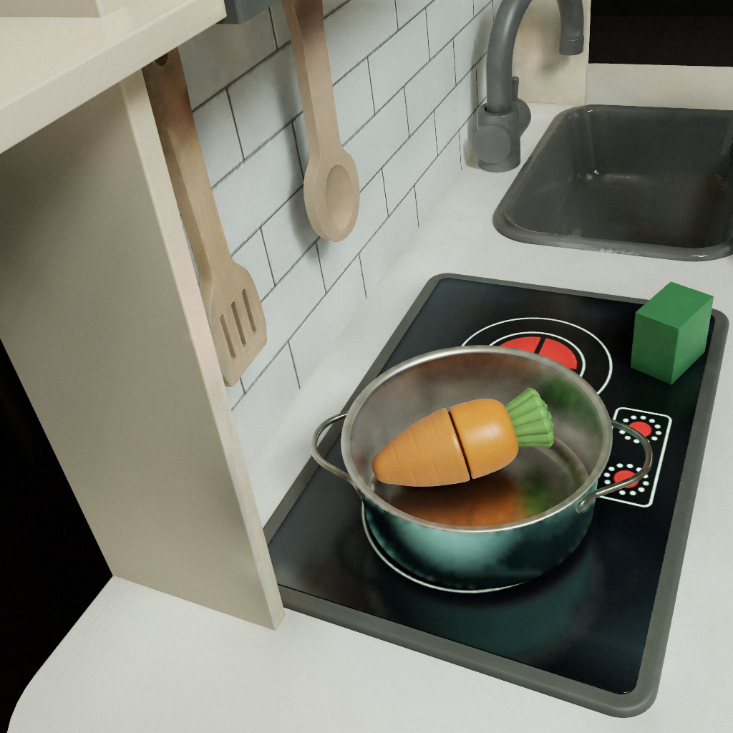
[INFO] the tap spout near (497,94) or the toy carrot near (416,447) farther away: the tap spout
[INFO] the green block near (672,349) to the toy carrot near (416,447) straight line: 0.154 m
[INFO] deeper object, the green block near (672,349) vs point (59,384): the green block near (672,349)
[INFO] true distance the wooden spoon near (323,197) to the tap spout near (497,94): 0.285 m
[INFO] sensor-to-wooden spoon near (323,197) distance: 0.432 m
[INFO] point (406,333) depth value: 0.523 m
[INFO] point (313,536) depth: 0.404 m
